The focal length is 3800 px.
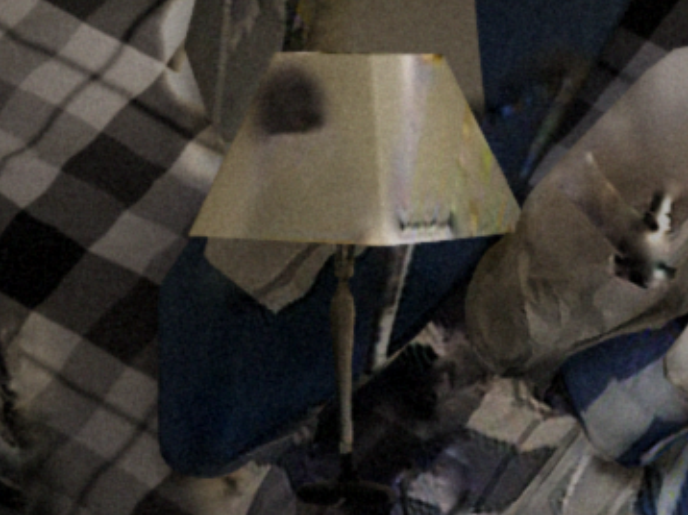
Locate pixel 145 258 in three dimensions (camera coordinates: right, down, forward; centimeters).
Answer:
(-24.6, 0.1, 470.7)

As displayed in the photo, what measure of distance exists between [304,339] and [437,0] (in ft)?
1.767

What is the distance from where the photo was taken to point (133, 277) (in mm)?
4706

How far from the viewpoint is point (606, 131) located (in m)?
4.424

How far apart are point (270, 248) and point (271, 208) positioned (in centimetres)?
35.1

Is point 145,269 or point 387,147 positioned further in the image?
point 145,269

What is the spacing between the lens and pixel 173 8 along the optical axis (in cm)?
492.8

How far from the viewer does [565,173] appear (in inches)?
175.65

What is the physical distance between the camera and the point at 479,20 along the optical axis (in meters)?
4.861

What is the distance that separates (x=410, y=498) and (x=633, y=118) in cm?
52.6

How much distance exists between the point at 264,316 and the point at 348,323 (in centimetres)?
20.8

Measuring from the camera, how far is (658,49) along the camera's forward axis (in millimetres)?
4859

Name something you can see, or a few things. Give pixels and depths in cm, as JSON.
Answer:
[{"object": "lamp", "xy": [387, 177], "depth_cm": 428.4}]

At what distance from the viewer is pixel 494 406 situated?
14.975 feet

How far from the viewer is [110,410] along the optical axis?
4.605 metres

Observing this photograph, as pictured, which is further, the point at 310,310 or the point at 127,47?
the point at 127,47

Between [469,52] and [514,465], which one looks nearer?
[514,465]

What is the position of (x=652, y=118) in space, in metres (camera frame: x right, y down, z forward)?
(0.356, -0.161, 4.379)
